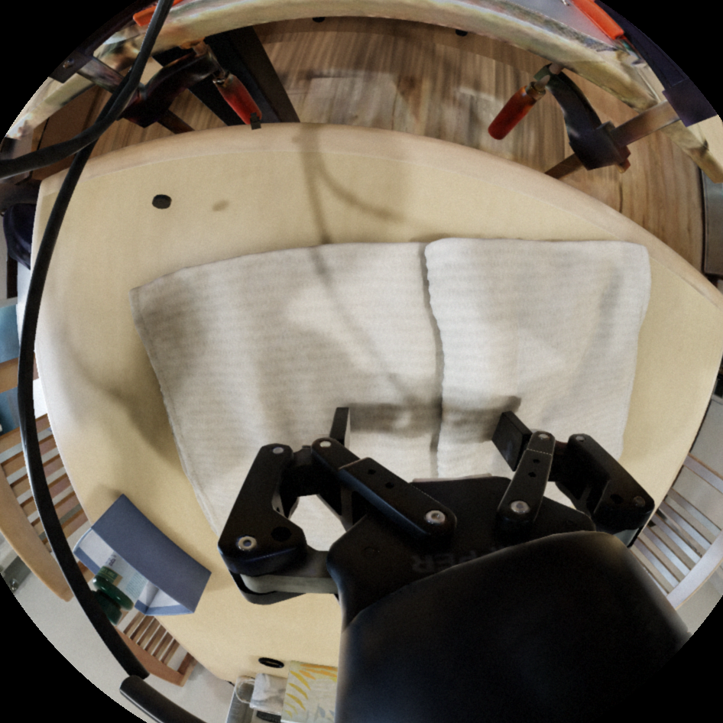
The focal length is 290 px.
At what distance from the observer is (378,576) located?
0.188 ft

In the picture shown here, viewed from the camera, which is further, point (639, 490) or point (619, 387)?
point (619, 387)

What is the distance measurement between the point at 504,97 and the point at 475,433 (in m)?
1.22

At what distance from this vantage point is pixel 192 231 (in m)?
0.14

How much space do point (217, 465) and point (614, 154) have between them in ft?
1.20

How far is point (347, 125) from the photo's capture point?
4.97 inches

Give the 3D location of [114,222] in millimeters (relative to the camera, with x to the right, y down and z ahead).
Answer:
(-171, -94, 136)

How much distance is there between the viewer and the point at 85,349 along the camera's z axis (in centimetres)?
16.2

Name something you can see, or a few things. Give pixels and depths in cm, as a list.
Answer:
- blue grey box (177, 574): 19.2 cm
- chair (656, 518): 43.3 cm

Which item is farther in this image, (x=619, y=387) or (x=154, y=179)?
(x=619, y=387)

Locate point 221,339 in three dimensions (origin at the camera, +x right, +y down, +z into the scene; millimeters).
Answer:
(-77, -12, 148)

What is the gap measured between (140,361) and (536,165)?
1.19 metres

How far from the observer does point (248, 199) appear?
0.443 ft

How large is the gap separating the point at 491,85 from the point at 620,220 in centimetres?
109.8

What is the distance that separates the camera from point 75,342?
0.526ft

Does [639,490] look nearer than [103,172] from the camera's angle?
Yes

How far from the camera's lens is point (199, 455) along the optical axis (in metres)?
0.17

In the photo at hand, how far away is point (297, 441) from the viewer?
0.542 feet
